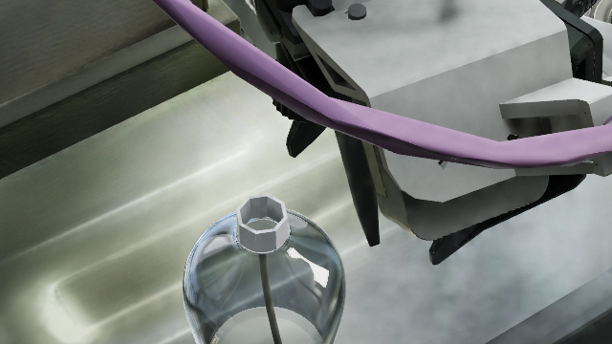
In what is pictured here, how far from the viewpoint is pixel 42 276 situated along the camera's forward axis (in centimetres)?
68.1

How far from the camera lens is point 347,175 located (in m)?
0.498

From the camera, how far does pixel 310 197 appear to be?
713 millimetres

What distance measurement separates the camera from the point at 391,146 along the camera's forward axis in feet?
0.981

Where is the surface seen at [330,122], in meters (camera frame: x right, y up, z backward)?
(0.005, 0.010, -0.293)

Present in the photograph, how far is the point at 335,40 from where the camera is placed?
0.371 metres

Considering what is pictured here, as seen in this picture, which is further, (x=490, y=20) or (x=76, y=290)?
(x=76, y=290)

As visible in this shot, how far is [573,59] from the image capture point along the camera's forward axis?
1.761 ft

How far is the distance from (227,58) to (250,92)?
0.474 metres

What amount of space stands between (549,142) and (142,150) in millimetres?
442

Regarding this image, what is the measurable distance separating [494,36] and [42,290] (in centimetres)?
37.3

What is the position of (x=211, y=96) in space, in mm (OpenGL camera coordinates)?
(-51, 41, -759)

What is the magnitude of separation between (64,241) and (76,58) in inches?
3.82

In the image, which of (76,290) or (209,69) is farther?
(209,69)

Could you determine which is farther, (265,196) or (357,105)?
(265,196)

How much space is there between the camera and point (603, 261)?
686 millimetres

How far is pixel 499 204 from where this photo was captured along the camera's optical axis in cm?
36.9

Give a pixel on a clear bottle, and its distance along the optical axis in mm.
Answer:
[227, 297], 570 mm
